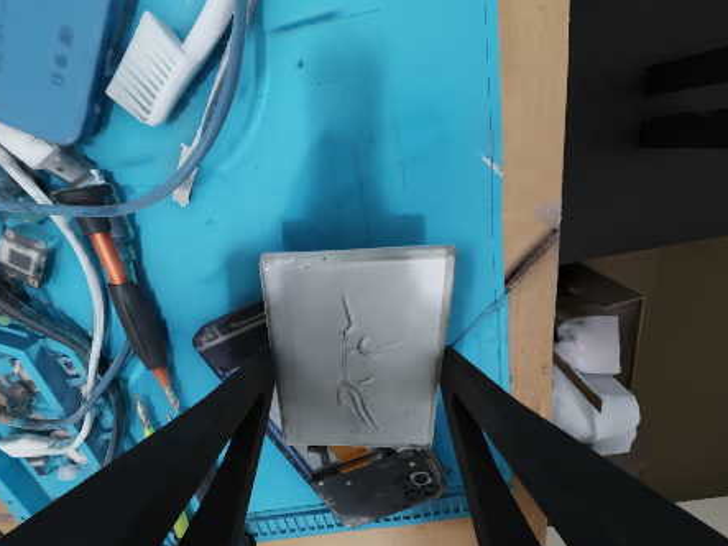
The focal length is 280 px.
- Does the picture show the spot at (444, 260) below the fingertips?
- no
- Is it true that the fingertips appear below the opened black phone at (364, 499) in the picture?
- no
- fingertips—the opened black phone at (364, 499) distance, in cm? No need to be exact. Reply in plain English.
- approx 13 cm
